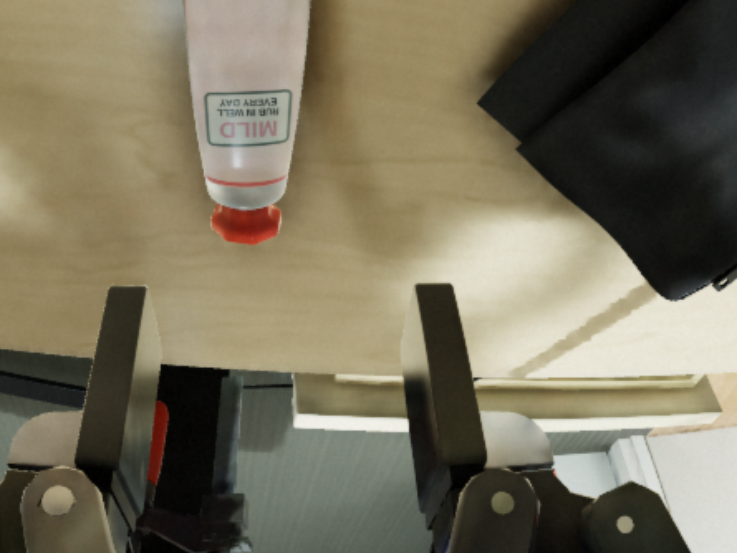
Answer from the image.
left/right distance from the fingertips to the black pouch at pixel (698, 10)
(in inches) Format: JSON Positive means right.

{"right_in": 3.7}

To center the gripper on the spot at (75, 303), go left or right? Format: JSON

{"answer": "left"}

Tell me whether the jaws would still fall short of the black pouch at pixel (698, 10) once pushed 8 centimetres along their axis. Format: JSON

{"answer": false}

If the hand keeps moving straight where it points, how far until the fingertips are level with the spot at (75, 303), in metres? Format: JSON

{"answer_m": 0.052}

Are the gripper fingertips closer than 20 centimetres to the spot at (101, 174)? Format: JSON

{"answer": true}

